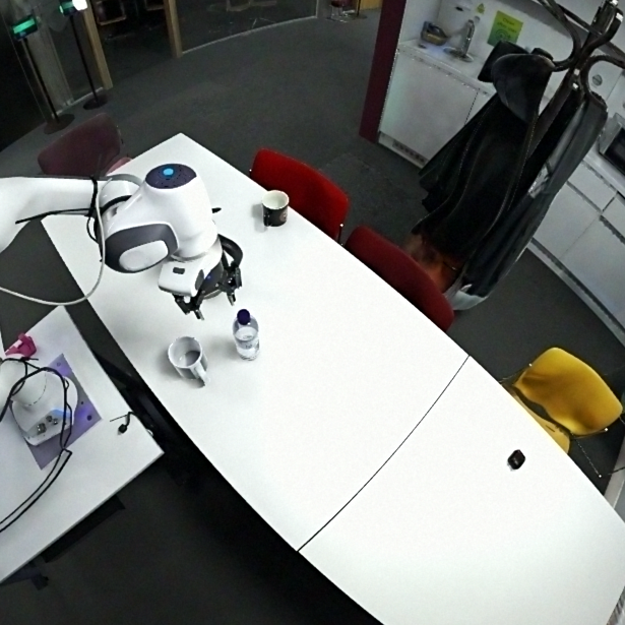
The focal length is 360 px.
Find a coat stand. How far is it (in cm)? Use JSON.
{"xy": [573, 64], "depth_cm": 55.9}
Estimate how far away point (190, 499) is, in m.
1.43
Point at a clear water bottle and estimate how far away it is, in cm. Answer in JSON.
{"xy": [244, 349], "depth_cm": 88.1}
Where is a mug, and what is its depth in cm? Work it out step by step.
Pixel: (185, 350)
Endpoints: (175, 368), (205, 355)
Apparent size = sqrt((205 - 175)^2 + (368 - 355)^2) = 33 px
Real size ≈ 8.5 cm
Depth = focal length * real size / apparent size = 360 * 8.5 / 33 = 92.7 cm
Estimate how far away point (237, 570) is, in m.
1.27
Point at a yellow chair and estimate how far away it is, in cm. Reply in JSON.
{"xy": [549, 377], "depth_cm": 101.6}
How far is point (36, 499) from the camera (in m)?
0.73
